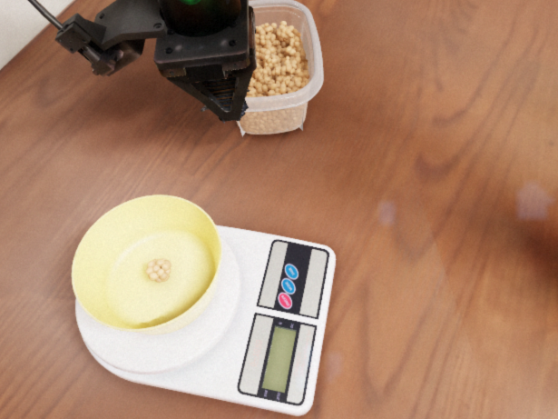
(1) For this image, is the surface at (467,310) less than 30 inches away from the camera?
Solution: yes
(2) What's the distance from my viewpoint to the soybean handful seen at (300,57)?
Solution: 21.9 inches
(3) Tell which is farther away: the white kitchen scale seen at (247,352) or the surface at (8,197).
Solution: the surface at (8,197)
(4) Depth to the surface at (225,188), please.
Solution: 20.8 inches
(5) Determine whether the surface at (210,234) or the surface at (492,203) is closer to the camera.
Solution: the surface at (210,234)
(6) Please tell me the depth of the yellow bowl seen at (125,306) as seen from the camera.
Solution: 16.6 inches
